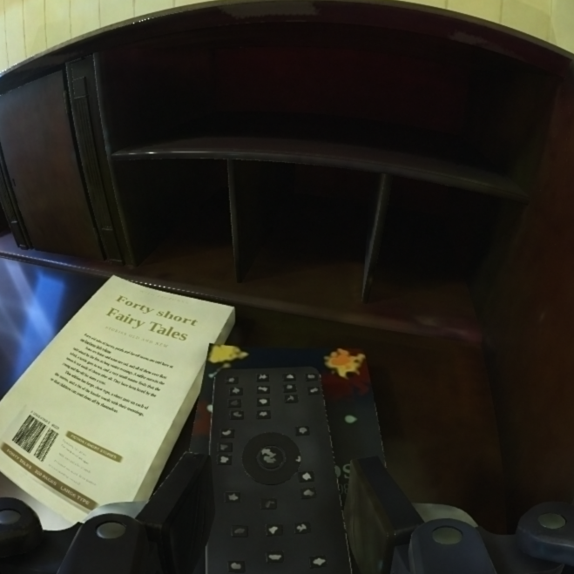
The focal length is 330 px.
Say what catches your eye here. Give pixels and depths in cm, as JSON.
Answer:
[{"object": "cream book", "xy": [106, 358], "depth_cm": 21.4}]

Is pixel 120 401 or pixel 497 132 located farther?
pixel 497 132

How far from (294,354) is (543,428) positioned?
6.66 inches

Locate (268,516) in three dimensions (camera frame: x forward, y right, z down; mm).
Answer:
(113, -8, 95)

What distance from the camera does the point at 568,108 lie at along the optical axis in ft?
0.447

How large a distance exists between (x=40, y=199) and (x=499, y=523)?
0.533m

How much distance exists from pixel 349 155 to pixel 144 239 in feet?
0.780

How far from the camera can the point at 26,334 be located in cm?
25.7

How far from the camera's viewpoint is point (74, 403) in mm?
180

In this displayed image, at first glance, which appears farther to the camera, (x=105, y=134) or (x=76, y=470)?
(x=105, y=134)

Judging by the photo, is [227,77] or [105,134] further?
[227,77]

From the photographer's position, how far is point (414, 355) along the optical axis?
25.5 cm

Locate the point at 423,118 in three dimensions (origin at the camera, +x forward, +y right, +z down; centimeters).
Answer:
(38.8, 18.8, -23.3)

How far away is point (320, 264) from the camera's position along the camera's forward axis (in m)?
0.347

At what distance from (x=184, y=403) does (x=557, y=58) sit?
1.103 feet

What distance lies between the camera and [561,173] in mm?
154

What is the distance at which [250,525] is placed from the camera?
11.0 cm

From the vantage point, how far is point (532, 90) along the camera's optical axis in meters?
0.180
